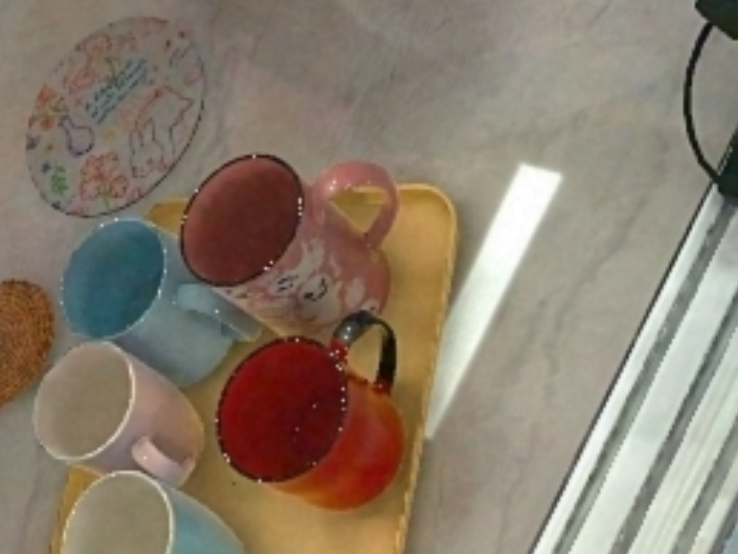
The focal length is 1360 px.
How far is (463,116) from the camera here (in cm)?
92.9

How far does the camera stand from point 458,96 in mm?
938

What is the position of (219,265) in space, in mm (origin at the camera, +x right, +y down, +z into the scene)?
(-95, -7, 866)

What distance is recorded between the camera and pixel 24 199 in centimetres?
110.3

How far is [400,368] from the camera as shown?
0.867 meters

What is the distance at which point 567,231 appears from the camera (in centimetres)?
85.9

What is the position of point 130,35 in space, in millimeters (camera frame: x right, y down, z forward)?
(-195, -196, 1113)

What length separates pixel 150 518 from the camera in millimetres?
857

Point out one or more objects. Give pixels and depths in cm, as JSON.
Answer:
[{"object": "brown woven coaster", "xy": [18, 317], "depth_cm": 104.4}, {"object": "pale pink cup", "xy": [93, 420], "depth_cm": 90.3}, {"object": "colourful patterned round coaster", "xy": [139, 133], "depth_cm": 106.5}, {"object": "red cup", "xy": [300, 406], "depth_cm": 86.9}]

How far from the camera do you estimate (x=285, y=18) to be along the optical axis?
1041 millimetres

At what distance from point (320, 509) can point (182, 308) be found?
0.158 meters

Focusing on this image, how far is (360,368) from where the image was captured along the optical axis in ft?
2.888

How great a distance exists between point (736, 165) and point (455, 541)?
26.7cm
